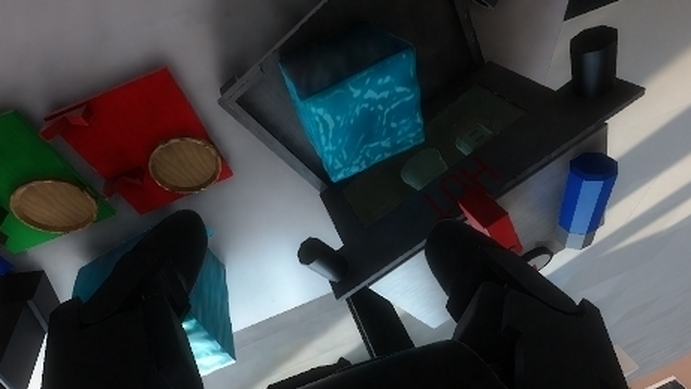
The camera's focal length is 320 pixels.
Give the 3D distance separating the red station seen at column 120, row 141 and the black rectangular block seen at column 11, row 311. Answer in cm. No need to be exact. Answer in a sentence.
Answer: distance from the red station seen at column 120, row 141 to the black rectangular block seen at column 11, row 311 is roughly 15 centimetres
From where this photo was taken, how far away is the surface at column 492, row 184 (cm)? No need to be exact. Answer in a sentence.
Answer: From the viewpoint of this photo, the surface at column 492, row 184 is 19 centimetres away.
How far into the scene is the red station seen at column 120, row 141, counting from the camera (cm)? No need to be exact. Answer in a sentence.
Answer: The range from the camera to the red station seen at column 120, row 141 is 19 centimetres.
